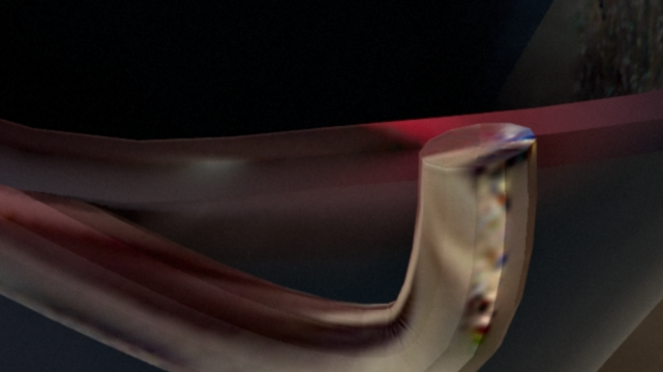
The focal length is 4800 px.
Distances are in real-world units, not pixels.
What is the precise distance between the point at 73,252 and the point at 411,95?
8.49 inches

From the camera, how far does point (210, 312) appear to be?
53.0 centimetres

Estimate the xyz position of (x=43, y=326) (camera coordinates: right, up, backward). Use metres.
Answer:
(-0.034, -0.017, -0.567)

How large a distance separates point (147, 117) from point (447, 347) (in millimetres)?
251

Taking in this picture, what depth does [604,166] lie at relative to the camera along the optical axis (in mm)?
559

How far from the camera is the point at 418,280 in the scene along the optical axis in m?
0.526

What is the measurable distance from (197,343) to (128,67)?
0.792 ft

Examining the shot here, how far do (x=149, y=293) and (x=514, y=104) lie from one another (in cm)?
20.2

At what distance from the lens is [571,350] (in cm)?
61.6

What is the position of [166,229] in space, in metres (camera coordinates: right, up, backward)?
(-0.019, -0.005, -0.545)

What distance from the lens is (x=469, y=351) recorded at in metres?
0.523

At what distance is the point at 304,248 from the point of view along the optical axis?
21.91 inches

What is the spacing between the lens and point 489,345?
20.64 inches

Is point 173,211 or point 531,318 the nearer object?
point 173,211

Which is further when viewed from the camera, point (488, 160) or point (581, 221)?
point (581, 221)

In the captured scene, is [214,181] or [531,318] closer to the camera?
[214,181]

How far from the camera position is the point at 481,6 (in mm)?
730

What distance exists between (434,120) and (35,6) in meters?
0.232

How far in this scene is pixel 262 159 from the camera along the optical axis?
53.3 centimetres

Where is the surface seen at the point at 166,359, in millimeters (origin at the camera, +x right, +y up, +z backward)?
(-18, -19, -531)
